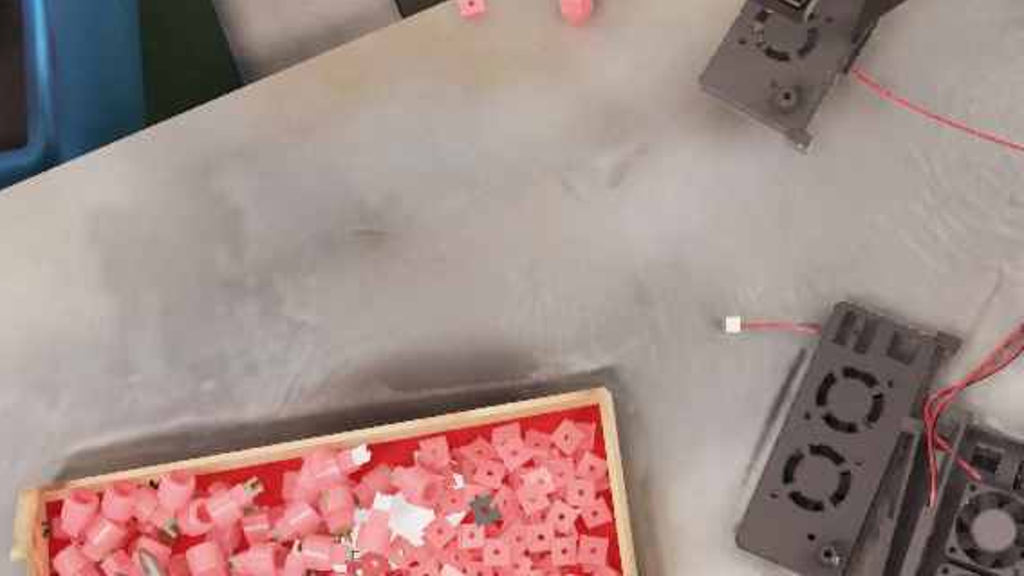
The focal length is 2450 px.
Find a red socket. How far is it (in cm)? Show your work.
Position in the image: (223, 502)
Edges: (211, 516), (260, 483)
Span in the image = sqrt((260 - 211)^2 + (516 - 483)^2) = 59 px
Real span: about 3.1 cm
Depth = focal length * real span / span in the image = 2450 * 3.1 / 59 = 128.7 cm
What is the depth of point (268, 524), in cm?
125.0
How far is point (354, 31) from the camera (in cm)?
193.6
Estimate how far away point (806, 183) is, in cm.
128.6
